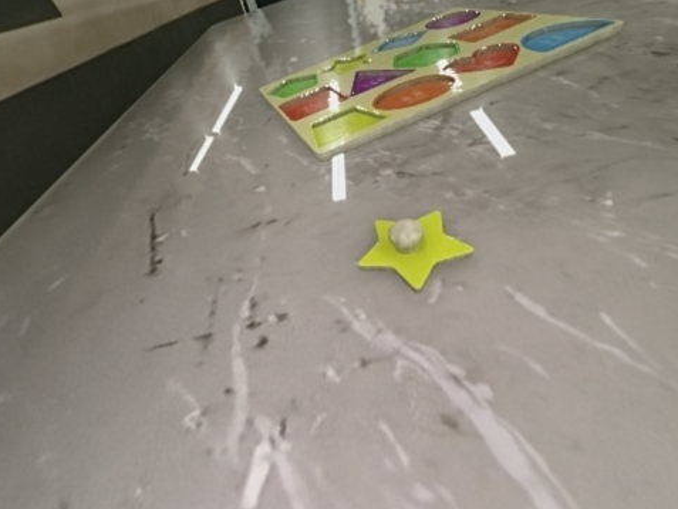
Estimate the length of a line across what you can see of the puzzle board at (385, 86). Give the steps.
True size ≈ 22.5 cm
Edge pixels: (288, 126), (558, 15)
Size in the image = √((558 - 288)² + (126 - 15)²) = 292 px
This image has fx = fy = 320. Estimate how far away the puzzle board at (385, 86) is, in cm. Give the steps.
Distance from the camera = focal length · true size / size in the image = 320 · 22.5 / 292 = 24.7 cm
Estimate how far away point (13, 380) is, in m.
0.14
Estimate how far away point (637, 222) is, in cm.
11.3
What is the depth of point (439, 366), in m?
0.10
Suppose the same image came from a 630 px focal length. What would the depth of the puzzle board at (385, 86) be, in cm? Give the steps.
Distance from the camera = focal length · true size / size in the image = 630 · 22.5 / 292 = 48.5 cm
